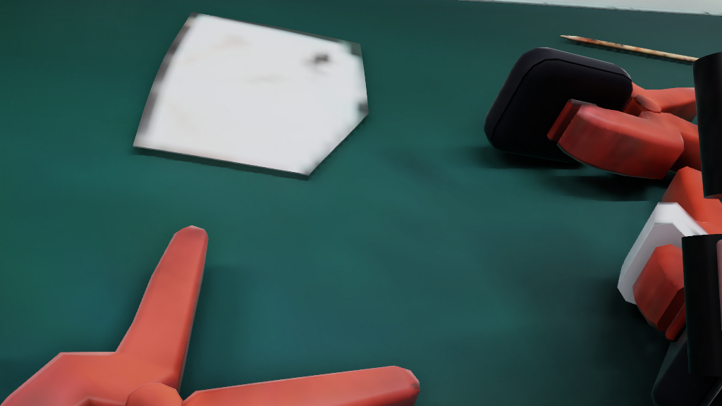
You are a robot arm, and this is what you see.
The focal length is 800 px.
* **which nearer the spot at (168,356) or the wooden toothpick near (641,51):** The spot at (168,356)
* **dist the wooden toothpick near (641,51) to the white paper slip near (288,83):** 6.5 in
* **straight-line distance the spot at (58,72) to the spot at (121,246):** 3.0 in
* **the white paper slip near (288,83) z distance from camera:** 10.0 in
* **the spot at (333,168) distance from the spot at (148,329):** 3.6 in
